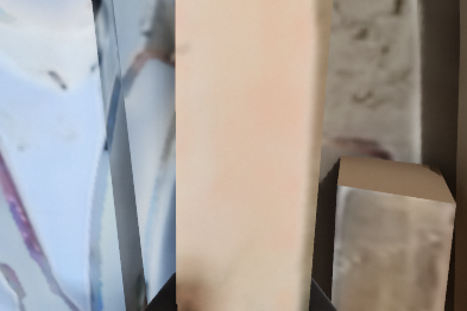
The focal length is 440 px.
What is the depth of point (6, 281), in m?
0.209
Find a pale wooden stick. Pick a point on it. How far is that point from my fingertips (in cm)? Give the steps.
Where the fingertips would meet: pixel (242, 293), depth ≈ 10.7 cm
Pale wooden stick: pixel (256, 8), depth ≈ 7.3 cm
Ahead = object depth - fingertip depth = 7.3 - 10.7 = -3.4 cm
Right of the fingertips ≈ 0.3 cm
Down from the fingertips ≈ -6.1 cm
Total distance = √(ahead² + right² + down²) = √((-3.4)² + 0.3² + (-6.1)²) = 7.0 cm
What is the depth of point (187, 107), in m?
0.077
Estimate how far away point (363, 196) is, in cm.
15.1
